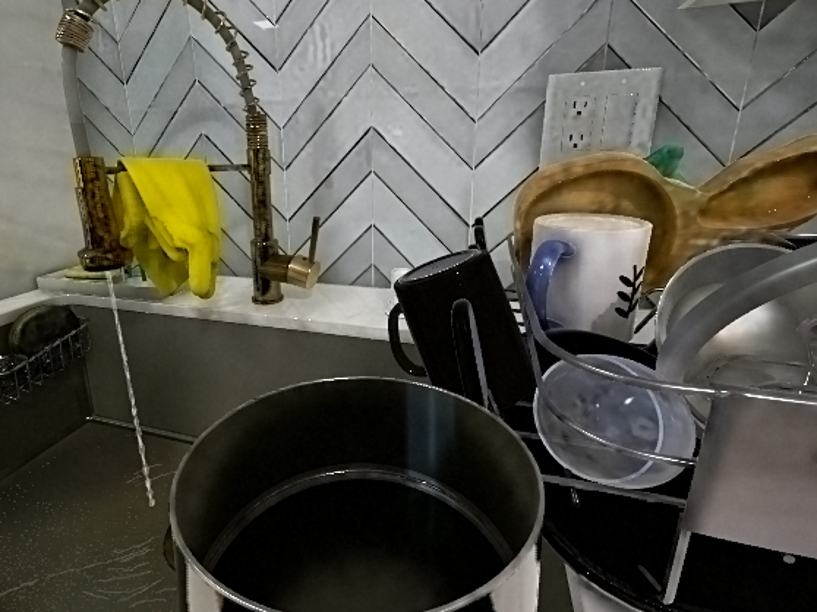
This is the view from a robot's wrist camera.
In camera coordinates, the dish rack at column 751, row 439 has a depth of 13.9cm.
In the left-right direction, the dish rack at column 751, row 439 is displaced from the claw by 13.8cm right.
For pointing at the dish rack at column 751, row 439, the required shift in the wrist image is up.
